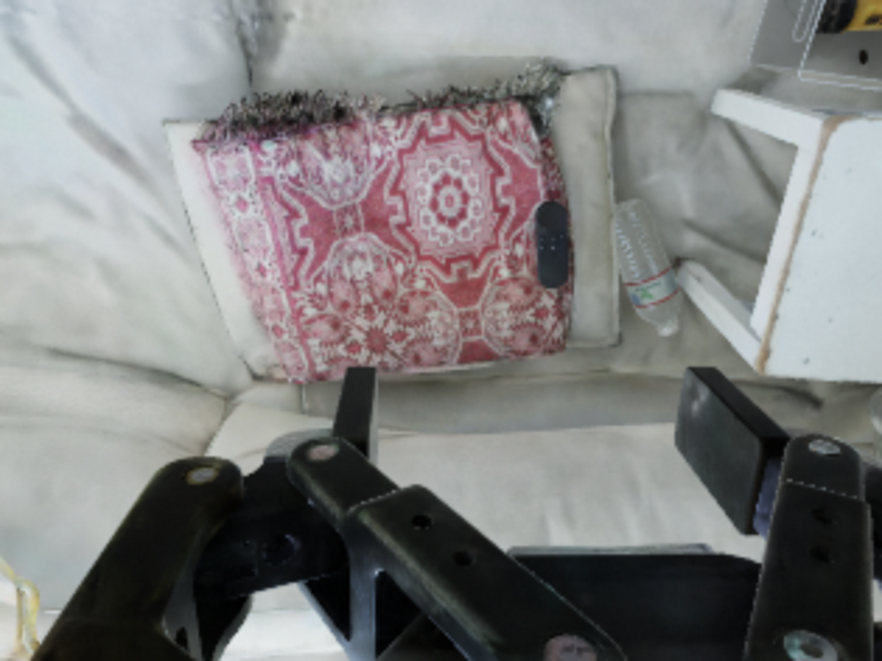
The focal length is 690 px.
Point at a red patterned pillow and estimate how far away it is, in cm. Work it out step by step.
Pixel: (457, 203)
Endpoints: (373, 92), (405, 375)
Apparent size = sqrt((405 - 373)^2 + (375 - 92)^2) = 285 px
Actual size: about 36.0 cm
Distance from the camera = focal length * actual size / apparent size = 690 * 36.0 / 285 = 87.2 cm
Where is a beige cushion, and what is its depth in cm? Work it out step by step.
Pixel: (575, 121)
Endpoints: (583, 70), (586, 346)
Apparent size = sqrt((586 - 583)^2 + (346 - 70)^2) = 276 px
Actual size: about 36.3 cm
Distance from the camera = focal length * actual size / apparent size = 690 * 36.3 / 276 = 90.7 cm
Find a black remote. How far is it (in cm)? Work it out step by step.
Pixel: (547, 245)
Endpoints: (551, 201), (551, 288)
Apparent size = 288 - 201 = 87 px
Actual size: about 11.0 cm
Distance from the camera = focal length * actual size / apparent size = 690 * 11.0 / 87 = 87.2 cm
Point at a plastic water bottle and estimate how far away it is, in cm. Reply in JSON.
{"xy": [639, 264], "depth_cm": 91.7}
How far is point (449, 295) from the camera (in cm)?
88.3
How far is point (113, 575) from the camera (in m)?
0.086
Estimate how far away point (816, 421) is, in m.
1.101
